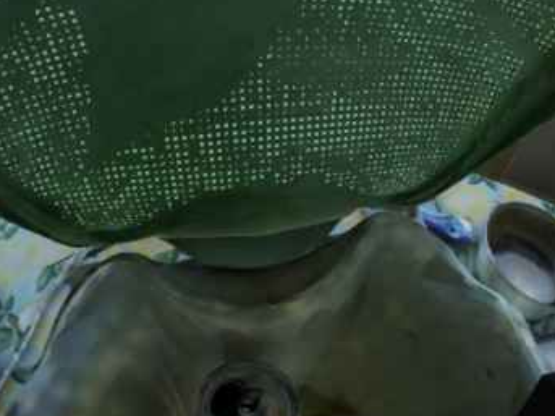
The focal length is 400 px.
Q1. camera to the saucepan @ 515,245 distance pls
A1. 20.0 inches.

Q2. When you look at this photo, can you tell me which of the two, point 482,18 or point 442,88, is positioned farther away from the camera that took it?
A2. Point 442,88.

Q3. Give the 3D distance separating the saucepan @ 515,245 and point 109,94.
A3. 22.0 inches.

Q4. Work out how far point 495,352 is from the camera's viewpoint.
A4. 7.4 inches.

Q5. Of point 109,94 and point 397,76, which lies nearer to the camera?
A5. Point 109,94.

